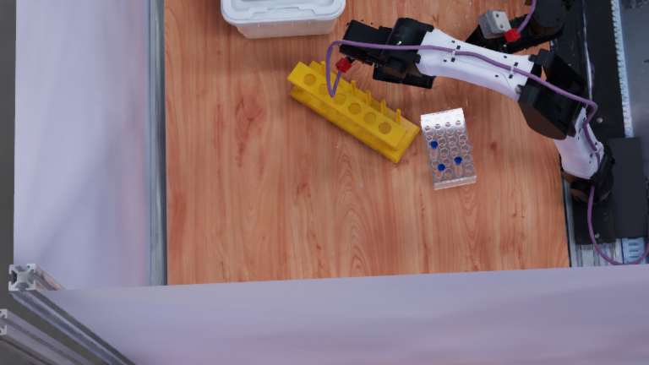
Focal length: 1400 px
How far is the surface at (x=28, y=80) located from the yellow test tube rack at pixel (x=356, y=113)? approximately 0.94 meters
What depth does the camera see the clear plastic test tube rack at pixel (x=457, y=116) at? approximately 2.53 meters
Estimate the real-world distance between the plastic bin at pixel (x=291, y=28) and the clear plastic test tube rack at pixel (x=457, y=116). approximately 0.34 meters
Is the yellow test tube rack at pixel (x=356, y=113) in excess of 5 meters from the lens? no
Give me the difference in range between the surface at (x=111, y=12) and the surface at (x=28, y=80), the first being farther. approximately 0.57 meters
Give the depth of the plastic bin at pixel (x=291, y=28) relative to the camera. approximately 2.52 meters
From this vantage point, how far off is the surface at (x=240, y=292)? approximately 1.62 meters
